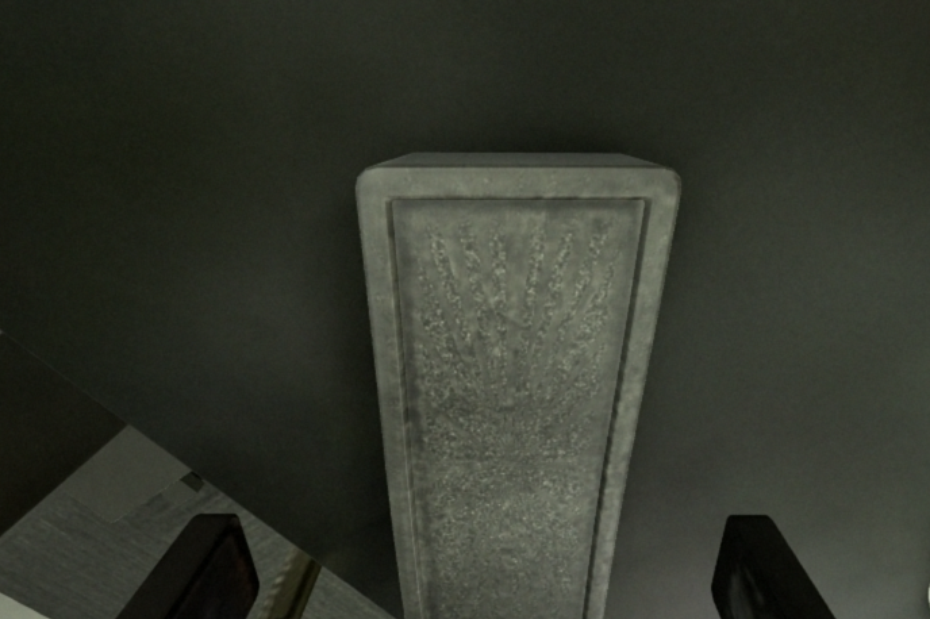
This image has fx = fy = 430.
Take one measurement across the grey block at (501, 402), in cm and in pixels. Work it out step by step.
Real size ≈ 4.9 cm
Edges: (378, 402), (640, 402)
Size in pixels = 640 - 378 = 262 px
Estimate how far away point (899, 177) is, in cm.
9.3
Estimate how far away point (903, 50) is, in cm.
8.3
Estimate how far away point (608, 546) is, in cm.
9.5
